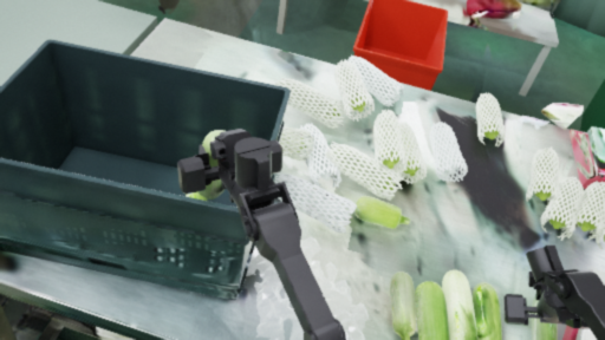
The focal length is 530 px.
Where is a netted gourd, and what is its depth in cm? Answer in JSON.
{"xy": [317, 105], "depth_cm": 166.2}
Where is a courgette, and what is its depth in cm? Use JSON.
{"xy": [428, 309], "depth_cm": 123.9}
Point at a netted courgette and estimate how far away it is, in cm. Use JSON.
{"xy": [489, 129], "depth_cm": 177.6}
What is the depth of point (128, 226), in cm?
110.4
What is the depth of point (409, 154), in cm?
159.8
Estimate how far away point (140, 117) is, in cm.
142.1
